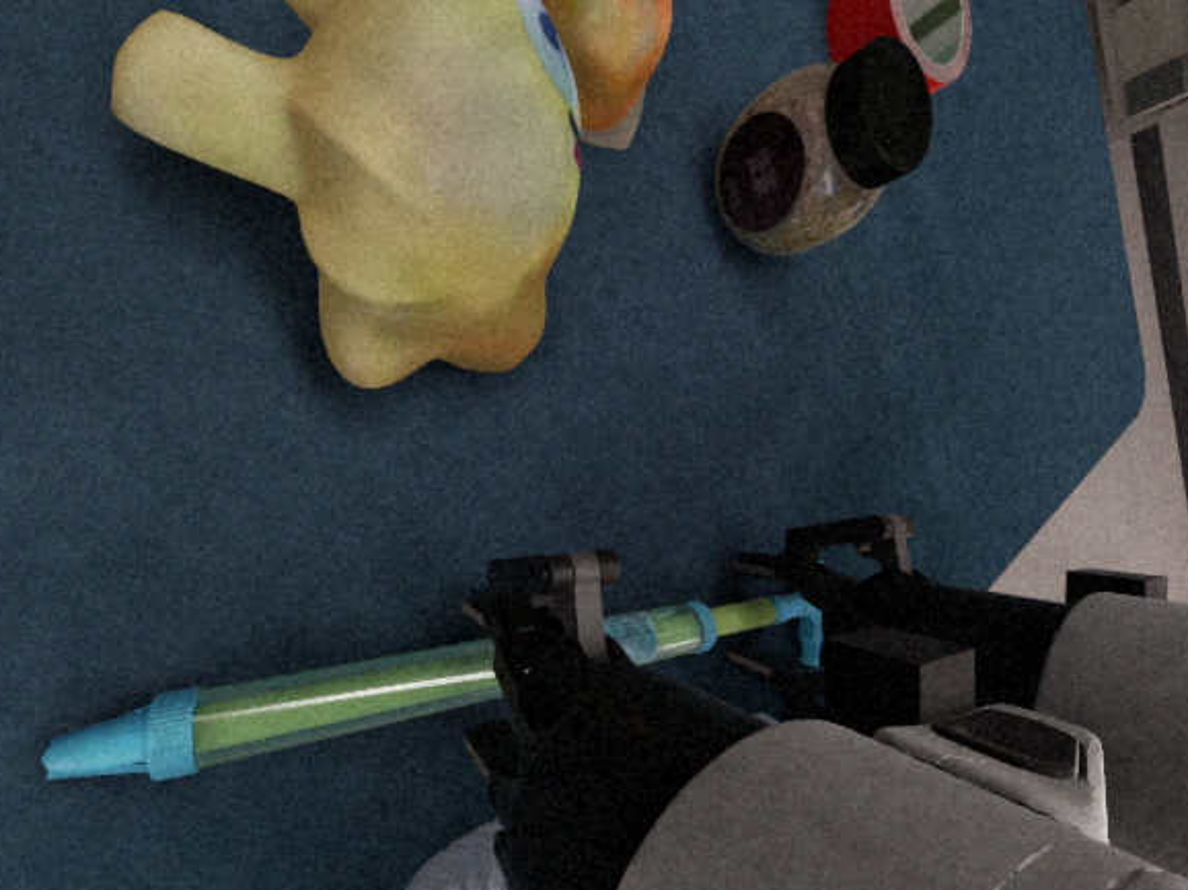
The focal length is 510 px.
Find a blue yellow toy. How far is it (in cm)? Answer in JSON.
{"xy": [305, 714], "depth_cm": 20.6}
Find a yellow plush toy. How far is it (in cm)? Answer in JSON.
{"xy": [420, 99], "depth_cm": 15.4}
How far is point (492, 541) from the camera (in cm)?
27.2
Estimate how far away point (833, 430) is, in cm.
39.5
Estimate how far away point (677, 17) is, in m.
0.321
